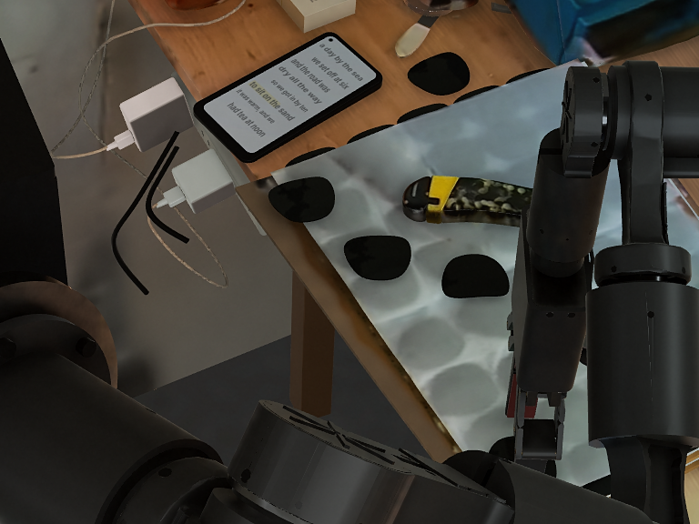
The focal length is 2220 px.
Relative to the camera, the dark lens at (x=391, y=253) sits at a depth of 1.8 meters.
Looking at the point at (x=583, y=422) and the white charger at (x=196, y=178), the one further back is the white charger at (x=196, y=178).
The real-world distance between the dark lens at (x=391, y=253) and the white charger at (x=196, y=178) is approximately 0.3 meters.
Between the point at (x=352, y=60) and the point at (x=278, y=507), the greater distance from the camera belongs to the point at (x=352, y=60).
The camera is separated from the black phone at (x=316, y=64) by 2.0 meters.
